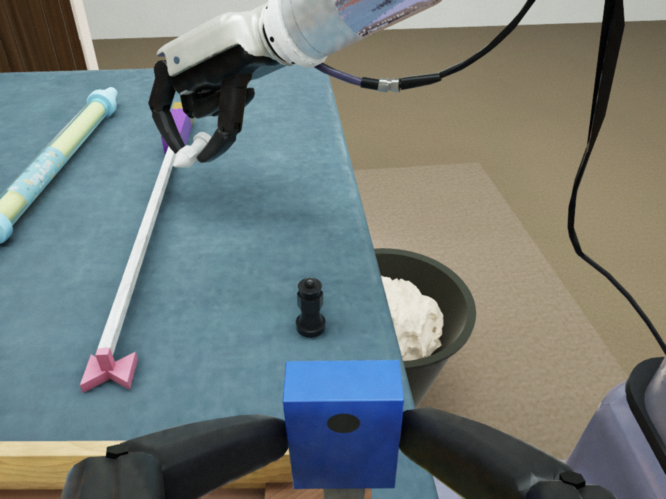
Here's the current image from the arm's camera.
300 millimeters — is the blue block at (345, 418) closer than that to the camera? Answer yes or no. Yes.
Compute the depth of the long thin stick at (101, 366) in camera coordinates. Roughly 356 millimeters.
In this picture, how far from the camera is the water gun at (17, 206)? Roughly 489 millimeters.
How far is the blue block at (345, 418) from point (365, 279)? Roughly 318 millimeters.
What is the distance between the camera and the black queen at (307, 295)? Roughly 372 millimeters.
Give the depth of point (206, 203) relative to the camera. Roughly 532 millimeters.
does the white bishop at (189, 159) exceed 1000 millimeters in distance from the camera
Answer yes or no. No.
